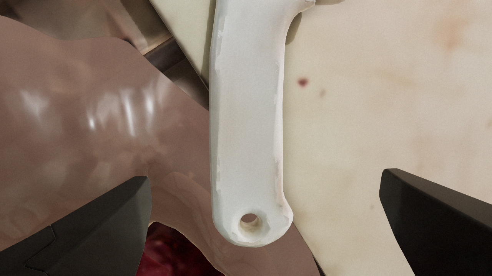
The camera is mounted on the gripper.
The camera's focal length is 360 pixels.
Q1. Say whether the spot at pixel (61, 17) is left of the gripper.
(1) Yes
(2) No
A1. (1) Yes

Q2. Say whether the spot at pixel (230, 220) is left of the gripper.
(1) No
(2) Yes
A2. (2) Yes

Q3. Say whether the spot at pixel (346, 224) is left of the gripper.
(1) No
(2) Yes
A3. (1) No

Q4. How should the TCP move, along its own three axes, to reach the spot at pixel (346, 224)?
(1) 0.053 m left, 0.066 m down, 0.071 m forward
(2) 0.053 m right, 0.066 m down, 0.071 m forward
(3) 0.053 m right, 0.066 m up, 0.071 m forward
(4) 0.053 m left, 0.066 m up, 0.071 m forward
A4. (2) 0.053 m right, 0.066 m down, 0.071 m forward

